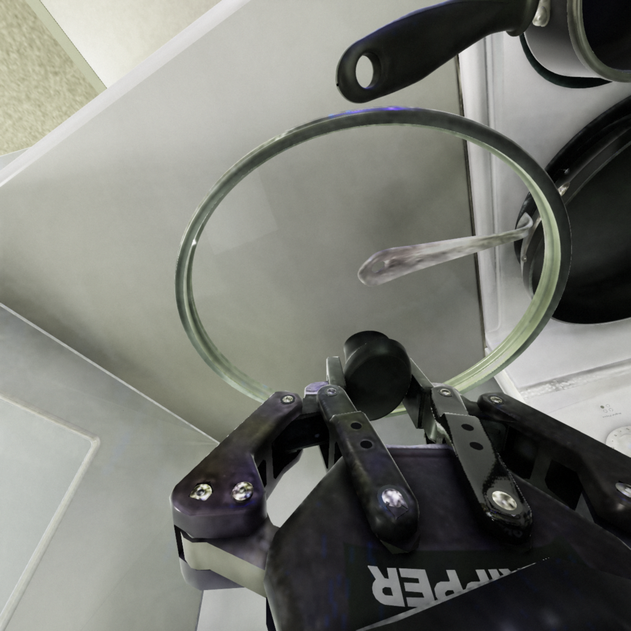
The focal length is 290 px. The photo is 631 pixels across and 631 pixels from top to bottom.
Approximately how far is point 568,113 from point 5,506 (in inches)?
29.99

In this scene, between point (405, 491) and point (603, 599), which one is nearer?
point (603, 599)

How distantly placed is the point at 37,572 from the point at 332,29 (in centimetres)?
64.8

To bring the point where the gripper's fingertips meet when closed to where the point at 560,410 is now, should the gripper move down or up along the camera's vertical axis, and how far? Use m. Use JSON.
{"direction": "down", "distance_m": 0.089}

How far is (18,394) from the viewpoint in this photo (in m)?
0.384

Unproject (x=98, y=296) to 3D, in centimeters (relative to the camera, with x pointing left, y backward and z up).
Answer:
(30.2, -40.0, 2.6)

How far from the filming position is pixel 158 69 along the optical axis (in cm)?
24.9

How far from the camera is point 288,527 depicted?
0.067 metres

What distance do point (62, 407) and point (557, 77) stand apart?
0.713 m

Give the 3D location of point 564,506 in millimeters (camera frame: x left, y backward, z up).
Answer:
(-64, -73, -49)

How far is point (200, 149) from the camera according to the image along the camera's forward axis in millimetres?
290

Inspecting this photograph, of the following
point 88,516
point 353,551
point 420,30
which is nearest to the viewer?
point 353,551

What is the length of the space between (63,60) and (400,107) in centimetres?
136.3

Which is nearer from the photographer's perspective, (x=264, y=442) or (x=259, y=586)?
(x=259, y=586)

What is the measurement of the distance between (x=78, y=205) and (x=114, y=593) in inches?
20.31

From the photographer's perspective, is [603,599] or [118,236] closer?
[603,599]

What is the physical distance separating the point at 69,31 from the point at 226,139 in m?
1.111

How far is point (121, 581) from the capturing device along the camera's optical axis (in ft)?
1.356

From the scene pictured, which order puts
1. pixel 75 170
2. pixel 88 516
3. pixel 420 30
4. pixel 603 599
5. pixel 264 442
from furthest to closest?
1. pixel 88 516
2. pixel 75 170
3. pixel 420 30
4. pixel 264 442
5. pixel 603 599

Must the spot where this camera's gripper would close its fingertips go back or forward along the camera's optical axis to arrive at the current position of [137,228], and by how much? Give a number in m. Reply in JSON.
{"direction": "forward", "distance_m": 0.171}

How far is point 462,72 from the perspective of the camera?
0.846ft

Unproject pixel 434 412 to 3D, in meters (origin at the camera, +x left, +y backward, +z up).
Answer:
(-0.046, -0.113, -0.038)

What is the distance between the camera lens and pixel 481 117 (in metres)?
0.275

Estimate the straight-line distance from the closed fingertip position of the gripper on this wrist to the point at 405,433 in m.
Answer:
0.456

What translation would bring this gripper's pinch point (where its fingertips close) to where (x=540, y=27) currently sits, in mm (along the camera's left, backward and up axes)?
(-136, -44, 246)

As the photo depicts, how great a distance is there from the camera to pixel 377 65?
0.175m

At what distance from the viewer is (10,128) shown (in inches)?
40.06
